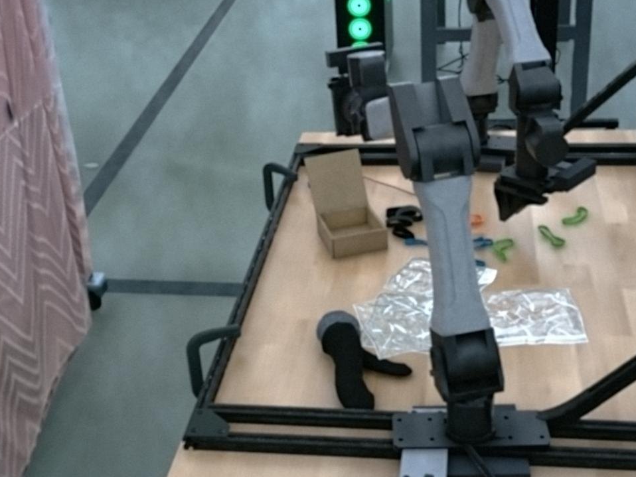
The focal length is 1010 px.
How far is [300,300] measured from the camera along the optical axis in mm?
1694

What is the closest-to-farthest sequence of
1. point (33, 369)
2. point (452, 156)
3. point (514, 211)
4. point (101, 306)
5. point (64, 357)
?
point (452, 156), point (514, 211), point (33, 369), point (64, 357), point (101, 306)

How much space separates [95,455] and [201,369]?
51.64 inches

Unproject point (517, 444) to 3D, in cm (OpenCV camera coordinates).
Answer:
(25.4, 26.3, 130.5)

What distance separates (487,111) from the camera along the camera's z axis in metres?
2.07

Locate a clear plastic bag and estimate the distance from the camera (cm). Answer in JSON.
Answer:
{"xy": [556, 320], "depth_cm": 157.6}

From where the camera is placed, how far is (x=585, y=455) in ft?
4.25

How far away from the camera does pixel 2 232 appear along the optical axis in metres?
2.39

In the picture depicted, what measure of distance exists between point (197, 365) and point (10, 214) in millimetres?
1113

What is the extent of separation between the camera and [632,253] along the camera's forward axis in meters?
1.77

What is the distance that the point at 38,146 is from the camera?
2715 millimetres

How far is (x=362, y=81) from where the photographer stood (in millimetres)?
1526

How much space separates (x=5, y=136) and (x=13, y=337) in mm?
494

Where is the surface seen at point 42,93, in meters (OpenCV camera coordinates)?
(-0.776, -0.409, 2.812)

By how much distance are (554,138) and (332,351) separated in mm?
508

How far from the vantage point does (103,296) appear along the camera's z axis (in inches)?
136.47

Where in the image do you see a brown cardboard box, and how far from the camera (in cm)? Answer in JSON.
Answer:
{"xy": [340, 192], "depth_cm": 189.0}

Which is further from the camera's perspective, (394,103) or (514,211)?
(514,211)

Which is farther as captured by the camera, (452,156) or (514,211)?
(514,211)
